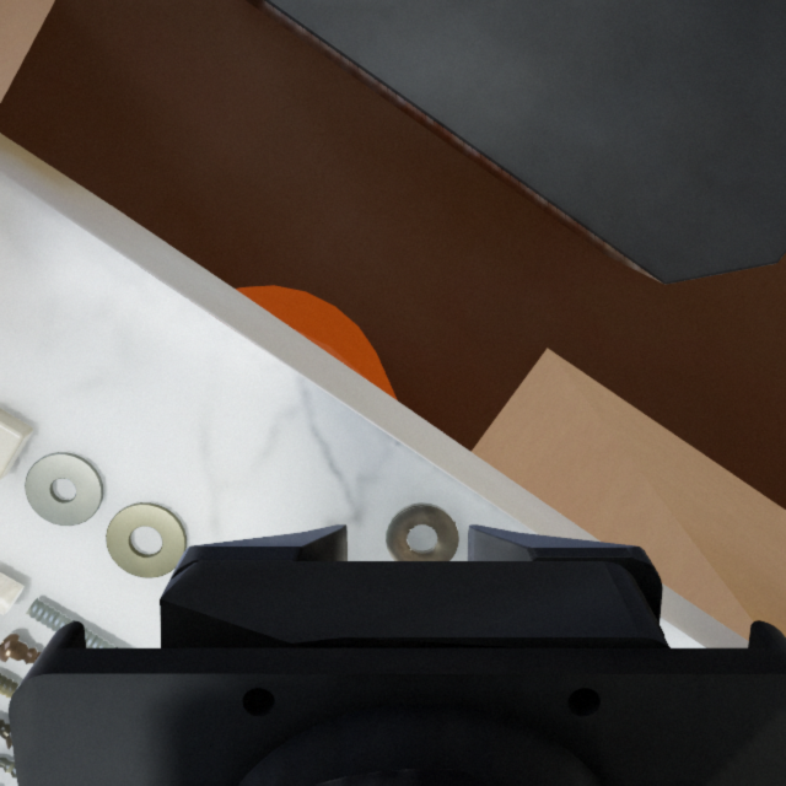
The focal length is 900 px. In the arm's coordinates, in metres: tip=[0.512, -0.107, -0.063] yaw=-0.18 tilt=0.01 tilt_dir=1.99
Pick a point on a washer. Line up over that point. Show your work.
Washer: pixel (445, 529)
Where the gripper would land: (407, 536)
Error right in the picture ≈ 0.010 m
Error up in the picture ≈ 0.003 m
Picture right, in the arm's axes = (cos(yaw), sin(yaw)) = (cos(-0.18), sin(-0.18)) = (0.984, -0.179)
Picture up, in the arm's axes = (-sin(yaw), cos(yaw)) = (0.179, 0.984)
Move = error right · picture right + error up · picture up = 0.010 · (0.984, -0.179) + 0.003 · (0.179, 0.984) = (0.010, 0.001) m
New position = tip + move = (0.512, -0.107) + (0.010, 0.001) = (0.522, -0.106) m
Length of the move = √(0.010² + 0.001²) = 0.010 m
Lined up already (within 0.02 m)? 0.010 < 0.02, so yes
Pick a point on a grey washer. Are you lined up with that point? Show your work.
Grey washer: pixel (58, 464)
Where the gripper would land: (407, 536)
Error right in the picture ≈ -0.085 m
Error up in the picture ≈ 0.019 m
Picture right, in the arm's axes = (cos(yaw), sin(yaw)) = (cos(-0.18), sin(-0.18)) = (0.984, -0.179)
Picture up, in the arm's axes = (-sin(yaw), cos(yaw)) = (0.179, 0.984)
Move = error right · picture right + error up · picture up = -0.085 · (0.984, -0.179) + 0.019 · (0.179, 0.984) = (-0.080, 0.034) m
New position = tip + move = (0.512, -0.107) + (-0.080, 0.034) = (0.432, -0.073) m
Length of the move = √((-0.080)² + 0.034²) = 0.087 m
Lined up (within 0.02 m)? 0.087 ≥ 0.02, so no
